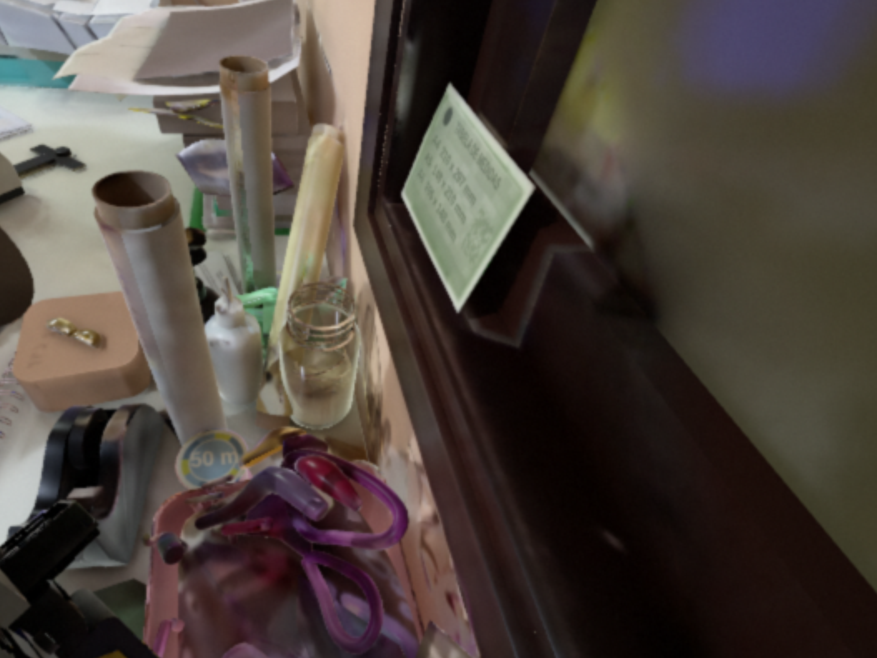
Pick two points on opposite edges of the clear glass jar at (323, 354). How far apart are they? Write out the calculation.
Physical span ~ 6.4 cm
Edge pixels: (279, 354), (359, 354)
Span in pixels = 359 - 279 = 80 px
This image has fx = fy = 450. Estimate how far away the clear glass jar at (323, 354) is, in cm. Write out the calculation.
Distance from the camera = focal length * physical span / span in pixels = 450 * 6.4 / 80 = 36.0 cm
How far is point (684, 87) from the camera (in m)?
0.145
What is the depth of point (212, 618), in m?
0.236
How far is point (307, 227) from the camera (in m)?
0.400
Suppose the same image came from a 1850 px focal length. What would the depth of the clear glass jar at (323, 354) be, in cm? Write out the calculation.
Distance from the camera = focal length * physical span / span in pixels = 1850 * 6.4 / 80 = 148.0 cm
